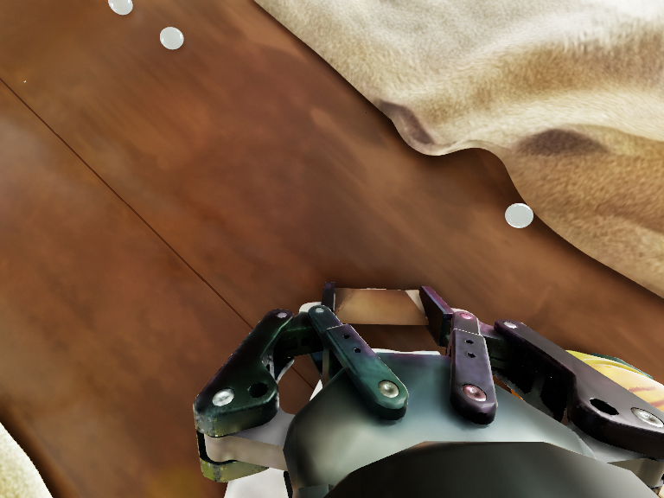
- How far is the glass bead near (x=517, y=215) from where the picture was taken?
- Approx. 6.8 inches
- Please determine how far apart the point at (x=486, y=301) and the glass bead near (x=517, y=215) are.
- Approx. 2.6 inches
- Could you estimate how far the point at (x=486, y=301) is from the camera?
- Approx. 6.8 inches
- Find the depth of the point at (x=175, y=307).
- Approx. 7.0 inches
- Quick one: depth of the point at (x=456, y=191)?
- Approx. 7.2 inches
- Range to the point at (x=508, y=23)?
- Approx. 7.4 inches
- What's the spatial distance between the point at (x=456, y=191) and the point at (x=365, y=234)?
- Approx. 3.1 inches
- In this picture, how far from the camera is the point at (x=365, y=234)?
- Approx. 7.1 inches
